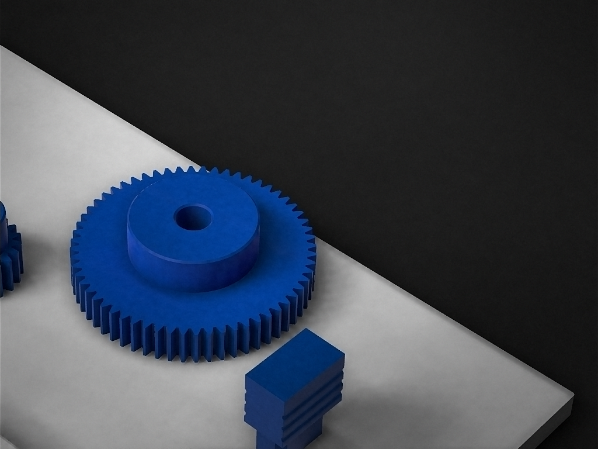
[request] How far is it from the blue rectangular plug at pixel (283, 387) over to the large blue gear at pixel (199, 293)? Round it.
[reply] ~5 cm
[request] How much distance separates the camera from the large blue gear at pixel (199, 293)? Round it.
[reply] ~52 cm
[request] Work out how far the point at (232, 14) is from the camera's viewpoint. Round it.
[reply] ~63 cm
